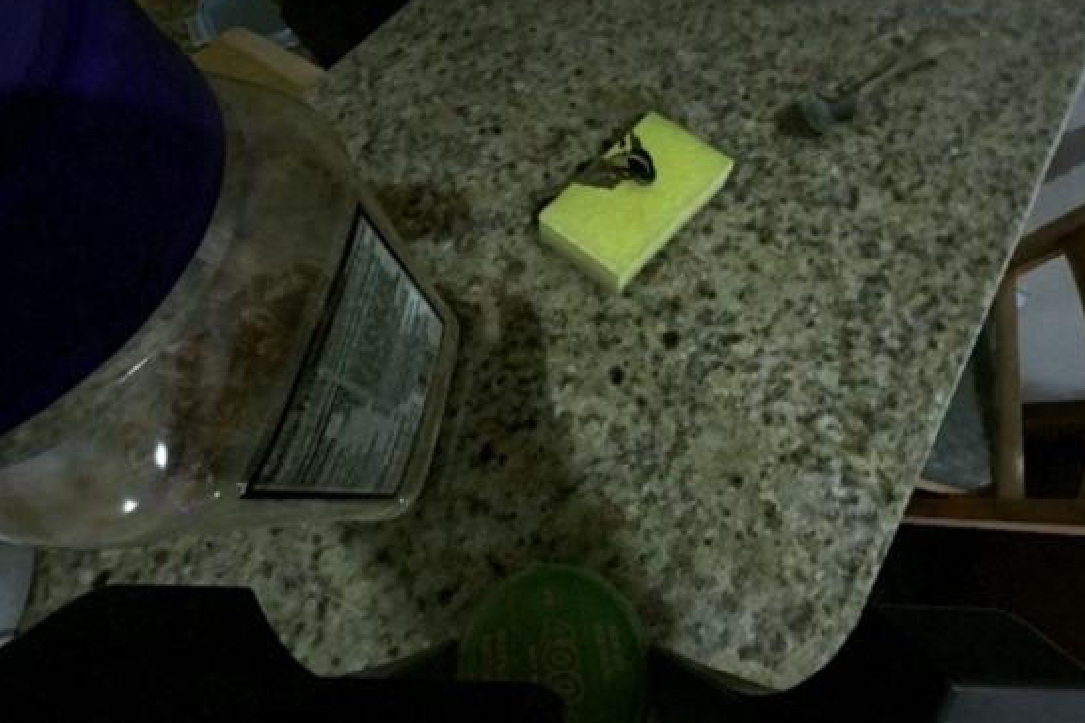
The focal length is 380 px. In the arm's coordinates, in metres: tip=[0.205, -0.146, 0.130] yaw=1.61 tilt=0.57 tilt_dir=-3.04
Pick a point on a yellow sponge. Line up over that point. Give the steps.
Yellow sponge: at (626, 234)
Going straight down, the gripper lands at: (557, 611)
Error right in the image ≈ 0.035 m
Error up in the image ≈ 0.209 m
Image right, in the arm's axes = (cos(yaw), sin(yaw)) = (cos(1.61), sin(1.61)) = (-0.039, 0.999)
Image up, in the arm's axes = (-sin(yaw), cos(yaw)) = (-0.999, -0.039)
Move = error right × image right + error up × image up = 0.035 × (-0.039, 0.999) + 0.209 × (-0.999, -0.039) = (-0.210, 0.027) m
New position = tip + move = (0.205, -0.146) + (-0.210, 0.027) = (-0.005, -0.119) m
Distance to move = √((-0.210)² + 0.027²) = 0.212 m
Lined up already (within 0.02 m)? 0.212 ≥ 0.02, so no
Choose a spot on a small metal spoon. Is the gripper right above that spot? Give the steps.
Small metal spoon: at (816, 107)
Going straight down, the gripper lands at: (557, 611)
Error right in the image ≈ 0.172 m
Error up in the image ≈ 0.325 m
Image right, in the arm's axes = (cos(yaw), sin(yaw)) = (cos(1.61), sin(1.61)) = (-0.039, 0.999)
Image up, in the arm's axes = (-sin(yaw), cos(yaw)) = (-0.999, -0.039)
Move = error right × image right + error up × image up = 0.172 × (-0.039, 0.999) + 0.325 × (-0.999, -0.039) = (-0.331, 0.159) m
New position = tip + move = (0.205, -0.146) + (-0.331, 0.159) = (-0.126, 0.013) m
Distance to move = √((-0.331)² + 0.159²) = 0.367 m
Lined up (within 0.02 m)? 0.367 ≥ 0.02, so no
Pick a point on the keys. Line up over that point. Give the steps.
Keys: at (636, 165)
Going straight down, the gripper lands at: (557, 611)
Error right in the image ≈ 0.041 m
Error up in the image ≈ 0.257 m
Image right, in the arm's axes = (cos(yaw), sin(yaw)) = (cos(1.61), sin(1.61)) = (-0.039, 0.999)
Image up, in the arm's axes = (-sin(yaw), cos(yaw)) = (-0.999, -0.039)
Move = error right × image right + error up × image up = 0.041 × (-0.039, 0.999) + 0.257 × (-0.999, -0.039) = (-0.258, 0.031) m
New position = tip + move = (0.205, -0.146) + (-0.258, 0.031) = (-0.053, -0.115) m
Distance to move = √((-0.258)² + 0.031²) = 0.260 m
Lined up already (within 0.02 m)? 0.260 ≥ 0.02, so no
